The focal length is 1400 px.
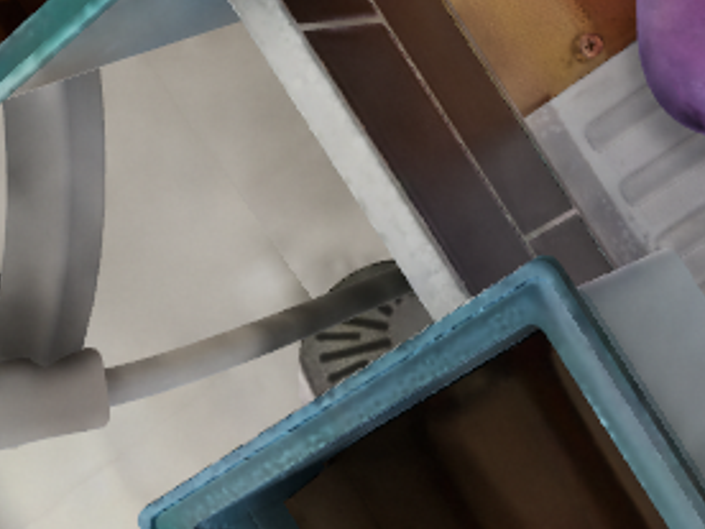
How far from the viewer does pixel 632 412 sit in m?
0.225

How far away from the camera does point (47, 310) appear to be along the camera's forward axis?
0.651 meters

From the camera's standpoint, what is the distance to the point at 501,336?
23.3cm

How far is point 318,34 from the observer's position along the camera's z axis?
32.1 centimetres

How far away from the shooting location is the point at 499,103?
0.390 m

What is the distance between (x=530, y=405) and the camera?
0.921ft

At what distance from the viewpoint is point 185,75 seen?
111.0 centimetres

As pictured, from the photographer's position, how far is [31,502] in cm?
126.4

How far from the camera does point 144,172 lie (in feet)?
3.751
